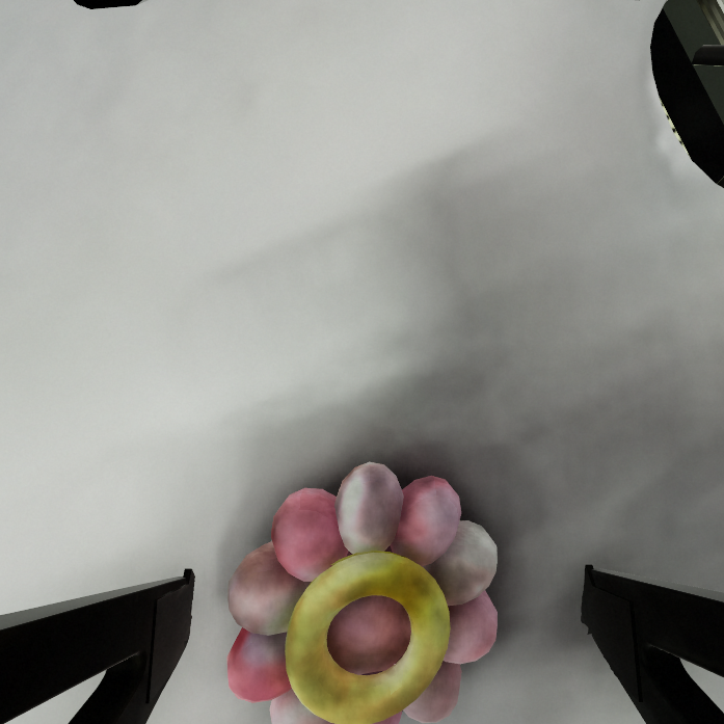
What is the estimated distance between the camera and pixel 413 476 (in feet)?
0.270

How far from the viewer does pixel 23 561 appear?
8.2 cm

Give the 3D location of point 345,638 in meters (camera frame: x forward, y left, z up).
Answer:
(0.065, 0.003, -0.061)

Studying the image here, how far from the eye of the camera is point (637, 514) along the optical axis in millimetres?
81

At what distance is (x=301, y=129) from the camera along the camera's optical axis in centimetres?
8.9

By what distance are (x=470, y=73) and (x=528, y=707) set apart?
0.185 m

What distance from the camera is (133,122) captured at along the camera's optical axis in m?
0.090

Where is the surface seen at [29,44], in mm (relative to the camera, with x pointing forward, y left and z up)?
(92, 100, 96)

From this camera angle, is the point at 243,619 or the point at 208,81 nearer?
the point at 243,619

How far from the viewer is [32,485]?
0.084 meters

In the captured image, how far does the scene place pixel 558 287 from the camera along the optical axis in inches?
3.35

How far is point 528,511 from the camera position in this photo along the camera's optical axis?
0.081m

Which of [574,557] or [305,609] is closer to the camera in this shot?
[305,609]

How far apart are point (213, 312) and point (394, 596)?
0.084 metres

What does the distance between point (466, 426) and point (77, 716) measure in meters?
0.094

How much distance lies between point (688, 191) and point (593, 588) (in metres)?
0.116
